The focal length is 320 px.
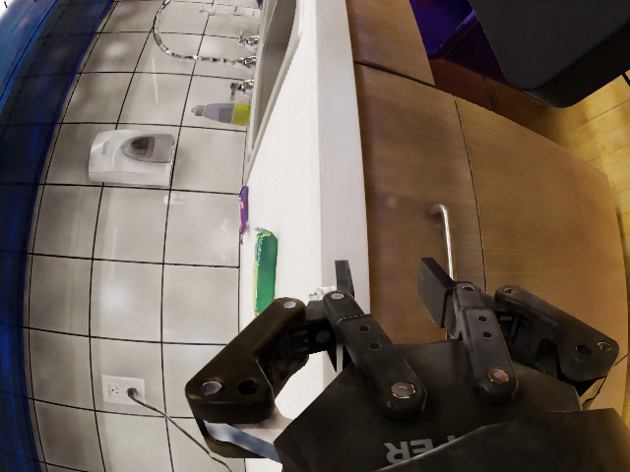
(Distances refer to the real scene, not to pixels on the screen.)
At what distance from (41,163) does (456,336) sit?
1.037 m

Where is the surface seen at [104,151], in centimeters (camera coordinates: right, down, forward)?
(-53.5, -21.4, 66.4)

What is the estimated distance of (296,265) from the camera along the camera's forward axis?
271 millimetres

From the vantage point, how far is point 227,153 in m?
0.865

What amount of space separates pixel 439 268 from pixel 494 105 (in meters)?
1.181

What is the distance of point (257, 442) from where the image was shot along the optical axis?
0.222 ft

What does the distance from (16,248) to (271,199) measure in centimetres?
73.2

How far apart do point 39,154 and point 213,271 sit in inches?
24.76

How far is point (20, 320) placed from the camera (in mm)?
560

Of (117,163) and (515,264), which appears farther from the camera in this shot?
(117,163)

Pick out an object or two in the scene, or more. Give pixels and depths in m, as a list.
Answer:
- dish soap bottle [226,113]: 0.795 m
- dispenser [149,149]: 0.687 m
- green snack bar [263,241]: 0.343 m
- faucet spout [198,59]: 0.809 m
- purple granola bar [244,199]: 0.678 m

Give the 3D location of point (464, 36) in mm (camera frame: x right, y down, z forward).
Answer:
(326, -436, 544)

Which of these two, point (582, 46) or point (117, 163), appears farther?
point (117, 163)

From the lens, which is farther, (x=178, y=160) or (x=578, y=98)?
(x=178, y=160)

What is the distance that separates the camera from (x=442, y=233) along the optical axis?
293 millimetres

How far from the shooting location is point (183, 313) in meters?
0.737

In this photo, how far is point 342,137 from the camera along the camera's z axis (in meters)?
0.243

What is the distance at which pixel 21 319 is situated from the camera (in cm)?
56.5
